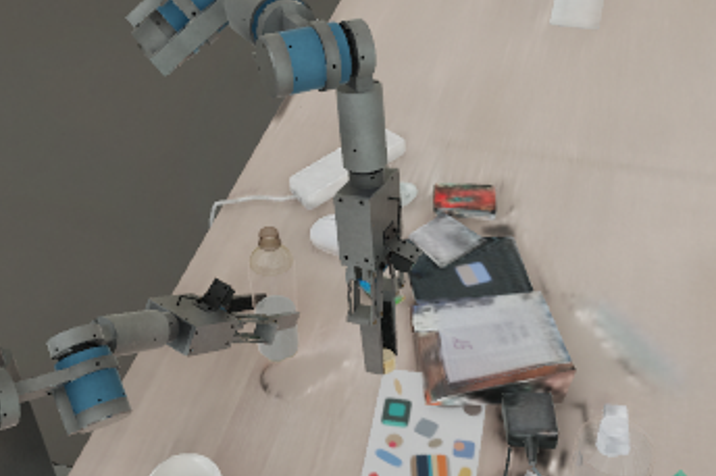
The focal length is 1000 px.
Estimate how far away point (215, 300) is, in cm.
123.8
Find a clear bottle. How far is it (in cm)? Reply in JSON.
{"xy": [279, 277], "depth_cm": 129.4}
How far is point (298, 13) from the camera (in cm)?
102.0
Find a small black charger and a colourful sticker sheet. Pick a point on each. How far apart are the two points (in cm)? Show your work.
Small black charger: at (538, 420), depth ≈ 132.0 cm
Colourful sticker sheet: at (429, 454), depth ≈ 131.5 cm
Gap across the image ≈ 15.0 cm
Depth gap = 132.0 − 131.5 = 0.5 cm
Distance = √(gap across the image² + depth gap²) = √(15.0² + 0.5²) = 15.0 cm
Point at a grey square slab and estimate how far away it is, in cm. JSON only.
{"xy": [458, 240], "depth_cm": 161.2}
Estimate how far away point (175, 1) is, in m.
1.166
